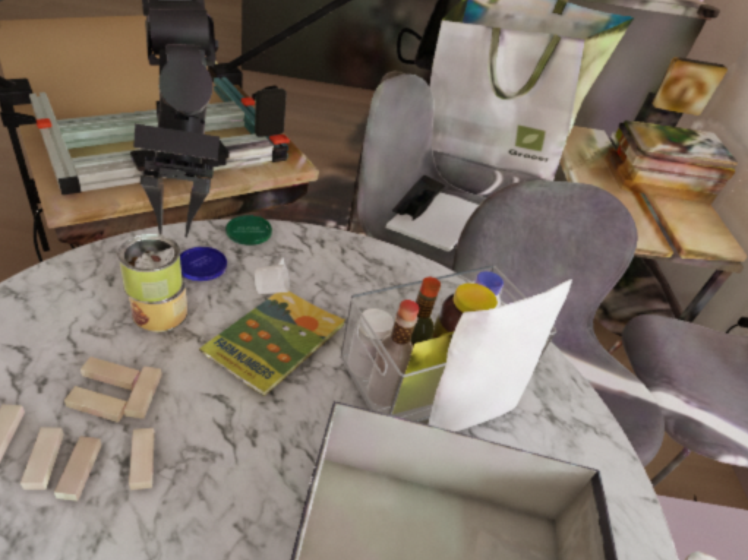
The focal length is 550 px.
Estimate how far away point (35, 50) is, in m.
1.638
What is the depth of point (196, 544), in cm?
61.7
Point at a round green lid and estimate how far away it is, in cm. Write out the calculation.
Location: (258, 234)
Edges: (225, 230), (272, 230)
Apparent size = 272 - 225 = 47 px
True size ≈ 8.7 cm
Distance = focal length · true size / apparent size = 550 · 8.7 / 47 = 101.8 cm
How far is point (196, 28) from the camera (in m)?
0.648
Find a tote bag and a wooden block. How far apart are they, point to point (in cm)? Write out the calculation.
Tote bag: at (524, 95), depth ≈ 177.2 cm
Wooden block: at (84, 458), depth ≈ 66.1 cm
Offset in the image plane ≈ 126.2 cm
Depth offset = 177.2 - 66.1 = 111.1 cm
Total distance = √(offset in the image plane² + depth offset²) = √(126.2² + 111.1²) = 168.1 cm
